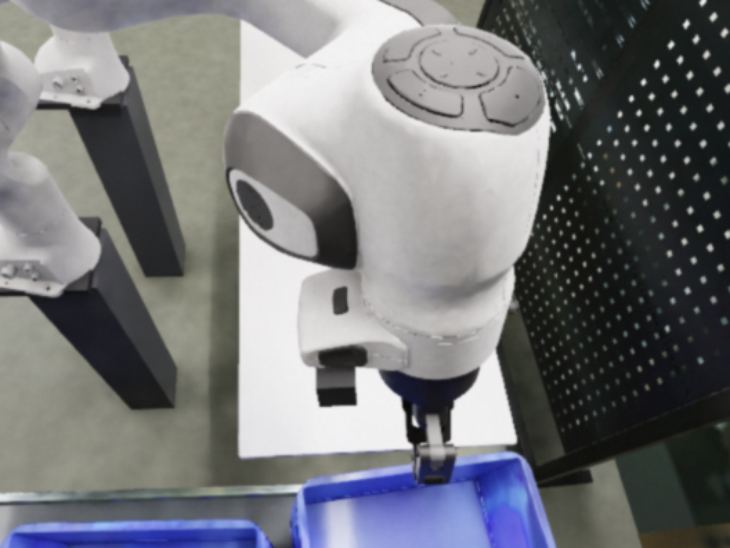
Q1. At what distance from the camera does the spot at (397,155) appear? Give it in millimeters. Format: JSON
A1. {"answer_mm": 213}

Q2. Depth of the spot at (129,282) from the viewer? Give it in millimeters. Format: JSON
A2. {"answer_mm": 1151}

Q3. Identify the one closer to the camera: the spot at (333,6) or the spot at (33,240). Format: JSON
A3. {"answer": "spot at (333,6)"}

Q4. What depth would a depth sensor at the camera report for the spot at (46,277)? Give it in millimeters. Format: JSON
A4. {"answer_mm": 888}

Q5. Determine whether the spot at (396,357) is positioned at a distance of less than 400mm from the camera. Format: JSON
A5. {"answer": true}

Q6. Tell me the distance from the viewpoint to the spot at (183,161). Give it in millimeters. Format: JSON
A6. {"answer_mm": 2148}

